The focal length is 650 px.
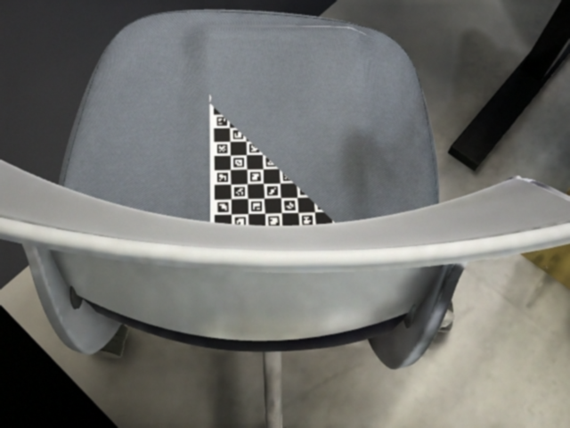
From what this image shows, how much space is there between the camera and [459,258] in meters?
0.304

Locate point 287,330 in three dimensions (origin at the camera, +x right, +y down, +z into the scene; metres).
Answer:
(0.002, 0.126, 0.705)

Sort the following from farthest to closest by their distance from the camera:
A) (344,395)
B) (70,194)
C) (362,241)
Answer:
(344,395) > (70,194) > (362,241)

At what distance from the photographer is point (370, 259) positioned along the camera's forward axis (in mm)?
296

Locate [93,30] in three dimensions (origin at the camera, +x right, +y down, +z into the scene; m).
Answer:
(-0.422, -0.402, 1.427)

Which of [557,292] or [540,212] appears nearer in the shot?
[540,212]

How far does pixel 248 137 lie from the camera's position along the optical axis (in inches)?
32.18

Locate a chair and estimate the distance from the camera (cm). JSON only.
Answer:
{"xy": [110, 226], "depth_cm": 39.3}

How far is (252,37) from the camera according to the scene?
2.883 feet

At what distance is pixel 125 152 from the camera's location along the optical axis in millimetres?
812

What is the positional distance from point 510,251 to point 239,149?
0.534 metres

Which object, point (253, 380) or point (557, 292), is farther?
point (557, 292)

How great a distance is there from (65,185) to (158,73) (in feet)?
0.639

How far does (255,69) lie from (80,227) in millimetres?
536

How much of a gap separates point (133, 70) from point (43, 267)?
1.087ft

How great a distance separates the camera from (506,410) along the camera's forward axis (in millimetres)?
1138

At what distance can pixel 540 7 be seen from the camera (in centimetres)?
152.1

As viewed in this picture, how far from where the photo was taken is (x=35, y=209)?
396 mm
